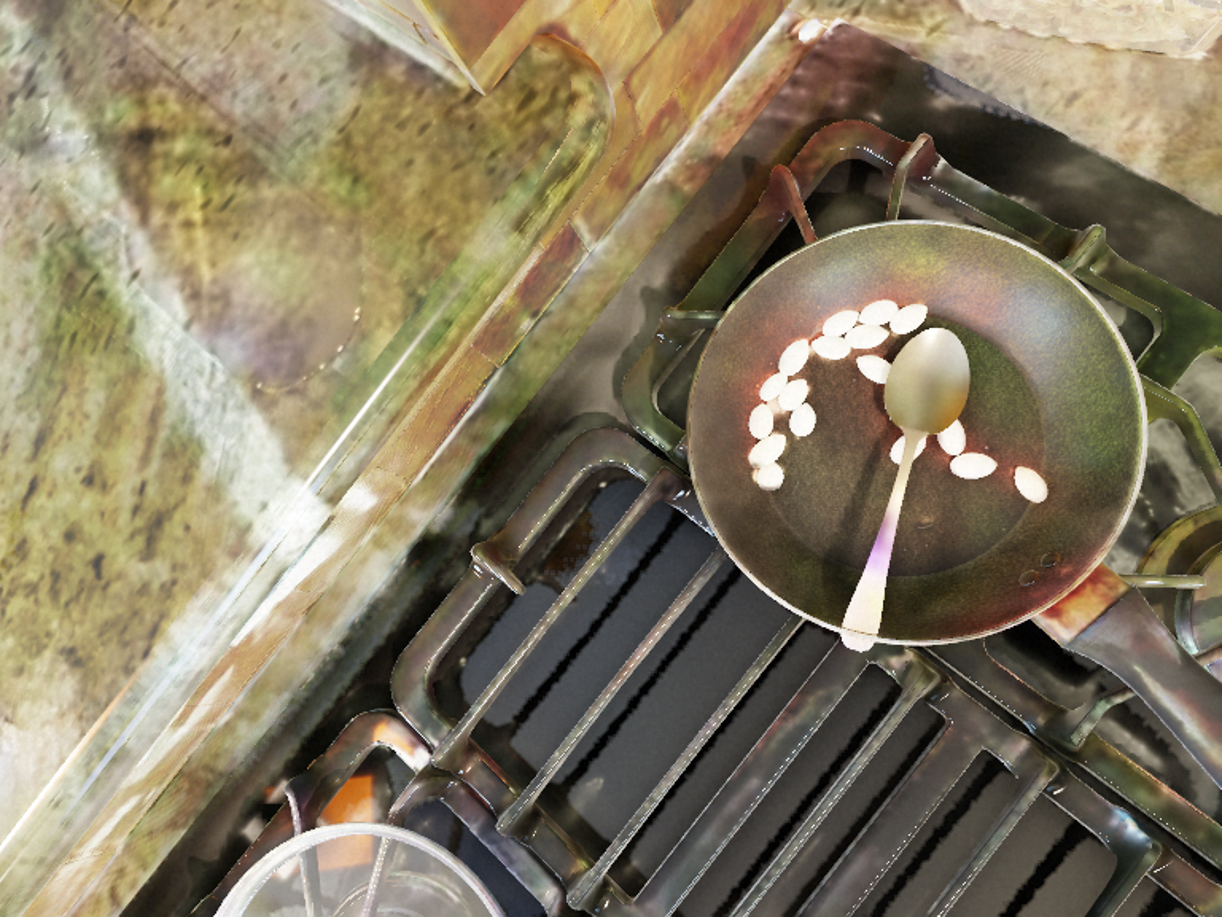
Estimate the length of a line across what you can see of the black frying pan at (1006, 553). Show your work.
Physical size ≈ 17.8 cm
Edge pixels: (931, 644), (1079, 281)
Size in pixels = √((1079 − 931)² + (644 − 281)²) = 392 px
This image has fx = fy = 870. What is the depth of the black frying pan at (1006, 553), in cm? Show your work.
Depth = focal length × physical size ÷ size in pixels = 870 × 17.8 ÷ 392 = 39.5 cm
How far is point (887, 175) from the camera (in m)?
0.52
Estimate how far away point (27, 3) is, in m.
0.51
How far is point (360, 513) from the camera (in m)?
0.55
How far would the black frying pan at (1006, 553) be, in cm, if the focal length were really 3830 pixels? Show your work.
Depth = focal length × physical size ÷ size in pixels = 3830 × 17.8 ÷ 392 = 173.9 cm
